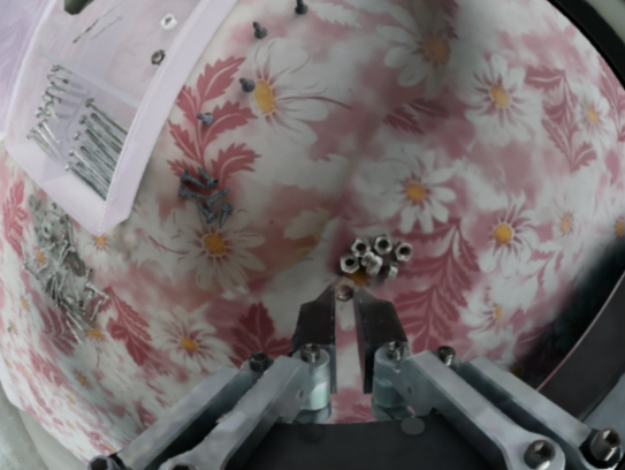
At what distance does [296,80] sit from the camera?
144 mm

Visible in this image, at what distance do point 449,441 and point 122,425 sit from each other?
15.25 inches

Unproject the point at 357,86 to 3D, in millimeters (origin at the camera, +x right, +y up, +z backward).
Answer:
(25, 83, -143)

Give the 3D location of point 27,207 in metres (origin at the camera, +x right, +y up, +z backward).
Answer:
(-0.282, 0.027, -0.178)

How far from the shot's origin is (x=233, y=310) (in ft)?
0.596

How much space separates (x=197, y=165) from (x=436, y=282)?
166mm

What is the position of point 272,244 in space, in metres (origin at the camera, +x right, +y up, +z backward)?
(-0.024, -0.006, -0.168)

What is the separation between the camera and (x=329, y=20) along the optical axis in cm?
13.3

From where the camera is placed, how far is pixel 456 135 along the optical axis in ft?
0.475

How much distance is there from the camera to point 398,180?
0.154 m

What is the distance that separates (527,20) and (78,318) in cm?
44.4

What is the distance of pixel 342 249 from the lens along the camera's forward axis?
0.545 feet

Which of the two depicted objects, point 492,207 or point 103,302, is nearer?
point 492,207

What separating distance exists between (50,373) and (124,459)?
42.4 centimetres

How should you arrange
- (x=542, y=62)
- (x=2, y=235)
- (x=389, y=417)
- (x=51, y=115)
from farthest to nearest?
(x=2, y=235) → (x=51, y=115) → (x=542, y=62) → (x=389, y=417)

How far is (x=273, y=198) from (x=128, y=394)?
10.22 inches

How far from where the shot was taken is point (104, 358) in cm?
21.0

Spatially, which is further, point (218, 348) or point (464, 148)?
point (218, 348)

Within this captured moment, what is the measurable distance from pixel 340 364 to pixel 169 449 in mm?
170

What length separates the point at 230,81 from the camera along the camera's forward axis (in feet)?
0.479

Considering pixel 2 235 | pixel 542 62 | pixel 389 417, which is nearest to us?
pixel 389 417

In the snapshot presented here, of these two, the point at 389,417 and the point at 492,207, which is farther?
the point at 492,207

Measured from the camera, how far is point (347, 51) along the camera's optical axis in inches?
5.42
